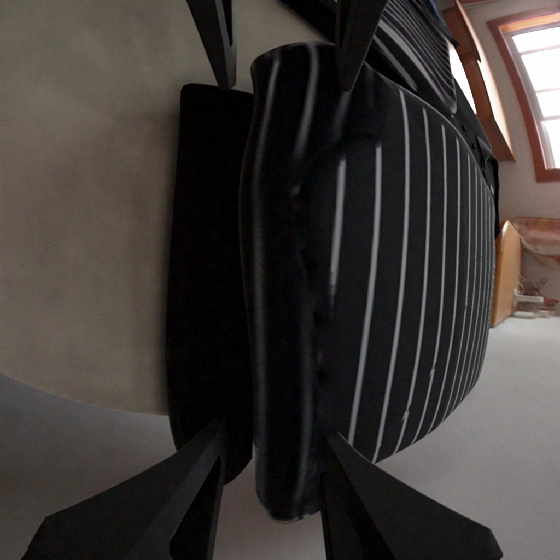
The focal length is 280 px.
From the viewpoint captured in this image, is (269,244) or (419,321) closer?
(269,244)

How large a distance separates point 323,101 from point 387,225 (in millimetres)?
45

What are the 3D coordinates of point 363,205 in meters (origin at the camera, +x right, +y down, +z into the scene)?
(0.025, -0.022, 0.080)

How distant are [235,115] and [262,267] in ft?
0.213

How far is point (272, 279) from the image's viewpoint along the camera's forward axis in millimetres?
79

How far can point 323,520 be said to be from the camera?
0.228ft

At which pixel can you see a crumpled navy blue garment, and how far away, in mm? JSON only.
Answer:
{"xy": [433, 13], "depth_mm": 286}

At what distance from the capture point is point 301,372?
7.8 cm

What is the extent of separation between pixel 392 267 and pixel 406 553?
0.260ft

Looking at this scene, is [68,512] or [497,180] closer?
[68,512]

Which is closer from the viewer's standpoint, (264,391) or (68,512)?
(68,512)

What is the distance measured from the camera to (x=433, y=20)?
286 millimetres

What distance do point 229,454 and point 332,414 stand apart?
5.6 cm

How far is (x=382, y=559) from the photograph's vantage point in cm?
2.8

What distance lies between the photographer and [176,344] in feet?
0.318

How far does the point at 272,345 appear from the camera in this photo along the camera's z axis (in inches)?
3.14

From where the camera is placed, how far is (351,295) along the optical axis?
79mm

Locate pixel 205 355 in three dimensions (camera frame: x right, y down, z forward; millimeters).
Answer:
(-27, 27, 98)
